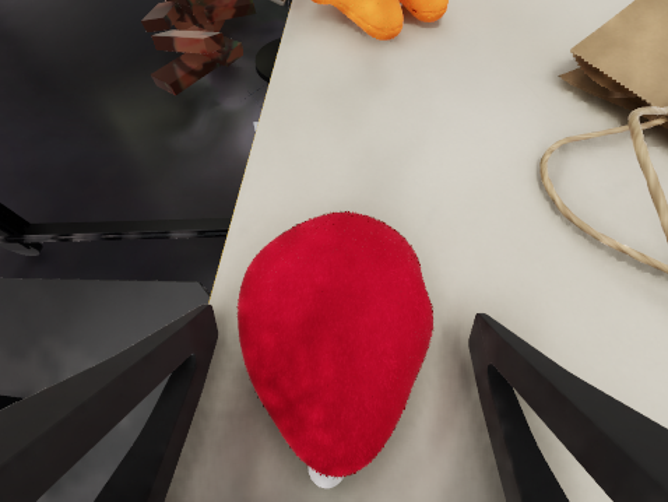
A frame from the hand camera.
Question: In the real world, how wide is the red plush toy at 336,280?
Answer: 2.2 inches

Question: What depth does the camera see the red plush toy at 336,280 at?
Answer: 3.5 inches

